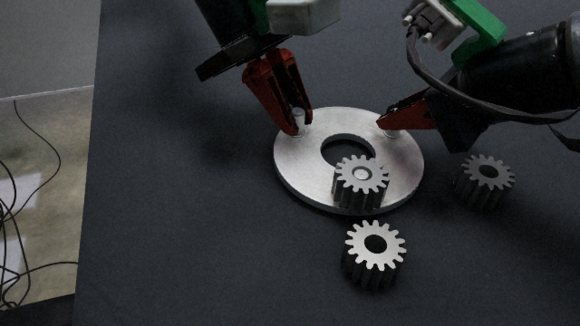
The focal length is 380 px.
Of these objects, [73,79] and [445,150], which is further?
[73,79]

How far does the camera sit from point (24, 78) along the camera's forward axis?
1.239m

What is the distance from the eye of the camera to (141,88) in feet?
1.451

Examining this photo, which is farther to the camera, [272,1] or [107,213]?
[107,213]

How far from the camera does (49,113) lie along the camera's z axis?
187.5 cm

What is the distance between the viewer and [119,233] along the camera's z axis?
0.296 m

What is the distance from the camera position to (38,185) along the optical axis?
153.3 centimetres

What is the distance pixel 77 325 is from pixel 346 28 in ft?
1.625

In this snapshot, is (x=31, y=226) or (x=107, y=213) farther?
(x=31, y=226)

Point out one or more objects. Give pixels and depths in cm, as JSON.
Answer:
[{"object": "silver planetary gear", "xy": [380, 251], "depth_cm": 27.6}]

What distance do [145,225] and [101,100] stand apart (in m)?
0.193

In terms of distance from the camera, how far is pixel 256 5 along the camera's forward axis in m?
0.294

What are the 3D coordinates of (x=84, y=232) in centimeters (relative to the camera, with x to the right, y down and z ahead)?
(-15.9, 5.4, 29.6)

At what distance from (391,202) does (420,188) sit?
0.043 metres

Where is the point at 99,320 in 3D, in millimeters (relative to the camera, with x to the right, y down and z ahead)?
(-123, 101, 247)

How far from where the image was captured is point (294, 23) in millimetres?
270

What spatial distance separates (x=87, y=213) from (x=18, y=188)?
1515 millimetres

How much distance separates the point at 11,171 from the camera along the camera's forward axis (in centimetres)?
158.5
